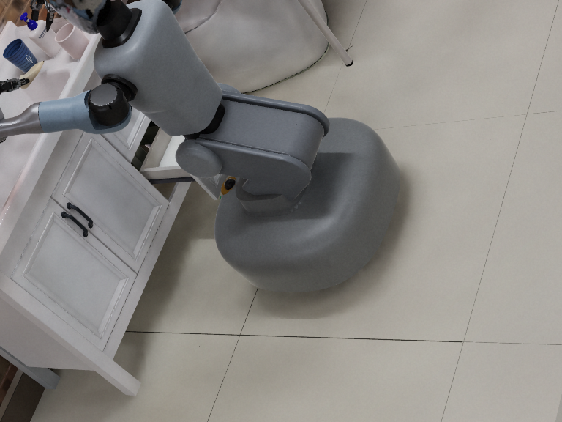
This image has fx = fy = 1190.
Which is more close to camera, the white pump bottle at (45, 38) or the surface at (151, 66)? The surface at (151, 66)
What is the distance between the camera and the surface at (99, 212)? 12.6 feet
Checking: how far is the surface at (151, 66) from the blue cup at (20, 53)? 2.7 feet
